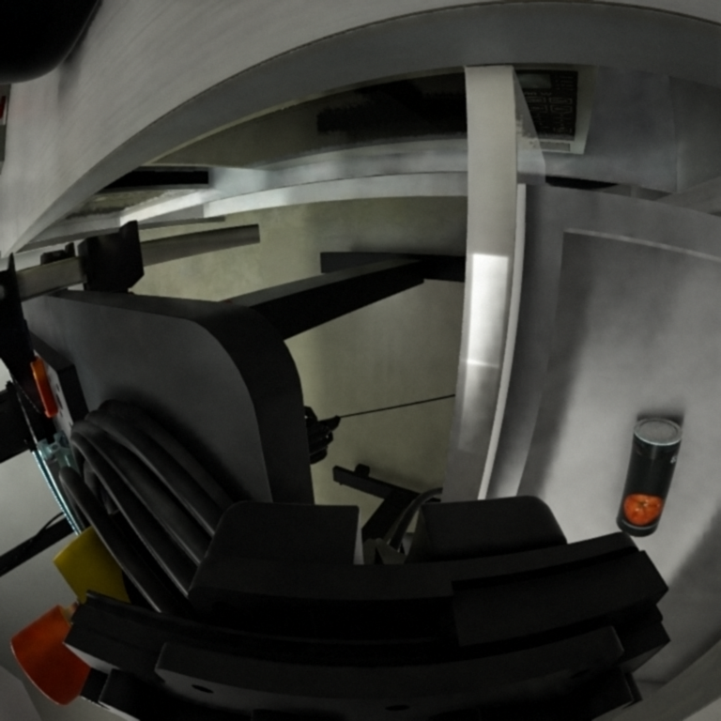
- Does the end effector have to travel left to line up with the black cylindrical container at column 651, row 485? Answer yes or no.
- No
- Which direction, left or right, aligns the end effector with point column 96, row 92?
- Left
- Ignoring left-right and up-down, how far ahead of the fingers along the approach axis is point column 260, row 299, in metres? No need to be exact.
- About 0.36 m
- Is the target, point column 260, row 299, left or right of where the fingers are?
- Left
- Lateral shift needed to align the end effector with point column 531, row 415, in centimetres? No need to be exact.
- Right: 7 cm
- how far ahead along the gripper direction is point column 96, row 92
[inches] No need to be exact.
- About 4 in
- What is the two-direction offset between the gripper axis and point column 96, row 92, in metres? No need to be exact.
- Left: 0.18 m, up: 0.24 m
